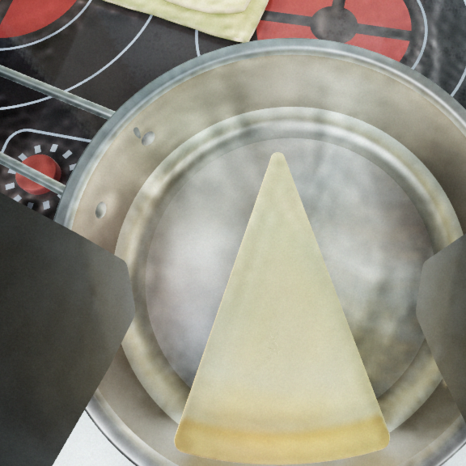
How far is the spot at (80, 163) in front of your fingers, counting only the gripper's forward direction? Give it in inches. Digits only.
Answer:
0.9
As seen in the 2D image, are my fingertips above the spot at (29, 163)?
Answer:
Nope.
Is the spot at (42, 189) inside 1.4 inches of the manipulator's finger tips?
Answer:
Nope.
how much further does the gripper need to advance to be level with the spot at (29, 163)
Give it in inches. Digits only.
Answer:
2.2
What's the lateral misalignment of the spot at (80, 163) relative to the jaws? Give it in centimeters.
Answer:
left: 4.2
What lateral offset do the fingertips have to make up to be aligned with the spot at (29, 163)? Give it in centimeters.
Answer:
left: 7.3
